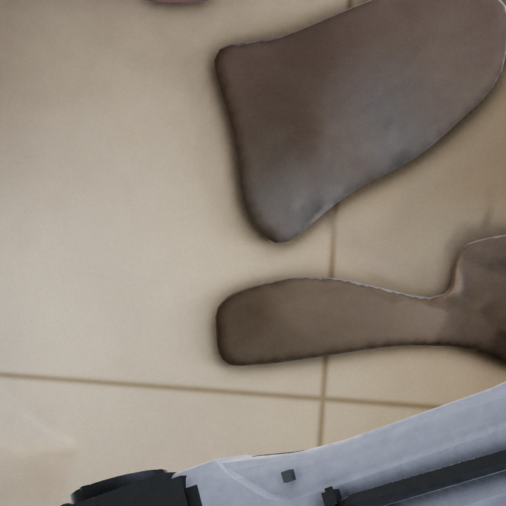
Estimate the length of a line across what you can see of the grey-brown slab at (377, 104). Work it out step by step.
Actual size ≈ 16.4 cm
Opposite edges: (235, 150), (503, 65)
Apparent size = √((503 − 235)² + (150 − 65)²) = 281 px
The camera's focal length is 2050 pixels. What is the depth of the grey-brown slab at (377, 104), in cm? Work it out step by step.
Depth = focal length × actual size ÷ apparent size = 2050 × 16.4 ÷ 281 = 119.6 cm
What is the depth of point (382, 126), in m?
1.179
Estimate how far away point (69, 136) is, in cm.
120.4
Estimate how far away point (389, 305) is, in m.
1.169
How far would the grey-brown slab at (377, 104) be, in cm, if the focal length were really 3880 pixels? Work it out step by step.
Depth = focal length × actual size ÷ apparent size = 3880 × 16.4 ÷ 281 = 226.4 cm
